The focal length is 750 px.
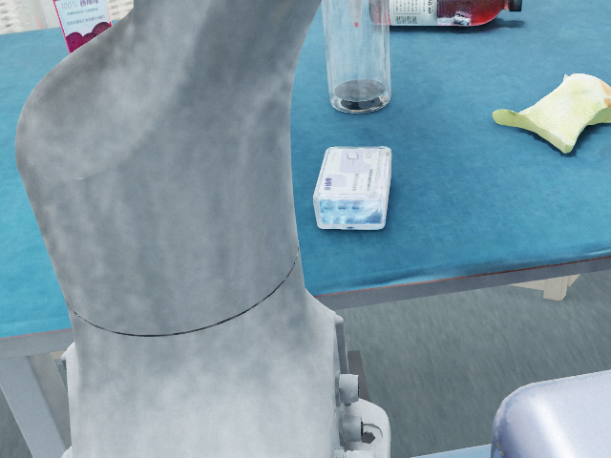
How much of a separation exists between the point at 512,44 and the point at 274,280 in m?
0.69

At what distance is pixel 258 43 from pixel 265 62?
1.0 cm

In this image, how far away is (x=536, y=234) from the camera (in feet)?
1.93

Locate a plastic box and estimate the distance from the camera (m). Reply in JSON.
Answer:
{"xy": [337, 190], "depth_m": 0.610}

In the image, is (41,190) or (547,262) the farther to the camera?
(547,262)

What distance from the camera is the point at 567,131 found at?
26.99 inches

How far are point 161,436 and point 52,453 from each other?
0.84 metres

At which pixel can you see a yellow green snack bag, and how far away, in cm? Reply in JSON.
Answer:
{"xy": [559, 109], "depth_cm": 70.0}

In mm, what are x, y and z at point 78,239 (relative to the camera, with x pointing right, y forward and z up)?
(-86, 283, -4)

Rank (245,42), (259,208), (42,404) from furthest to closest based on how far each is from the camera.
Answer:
(42,404), (259,208), (245,42)

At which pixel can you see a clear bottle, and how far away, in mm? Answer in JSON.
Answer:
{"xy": [369, 68], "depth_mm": 759}

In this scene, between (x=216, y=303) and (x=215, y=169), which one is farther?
(x=216, y=303)

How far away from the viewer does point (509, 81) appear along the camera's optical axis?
2.697 feet

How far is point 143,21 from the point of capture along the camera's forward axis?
0.24 metres

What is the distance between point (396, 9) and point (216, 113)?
757mm

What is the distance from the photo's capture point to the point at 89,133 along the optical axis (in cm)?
25.9

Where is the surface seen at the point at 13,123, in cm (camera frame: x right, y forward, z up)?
(-33.1, 85.2, 12.0)

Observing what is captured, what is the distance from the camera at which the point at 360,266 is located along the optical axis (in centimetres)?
57.6

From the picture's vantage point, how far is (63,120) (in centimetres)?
26.6

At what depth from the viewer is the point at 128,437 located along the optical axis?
31.4 cm
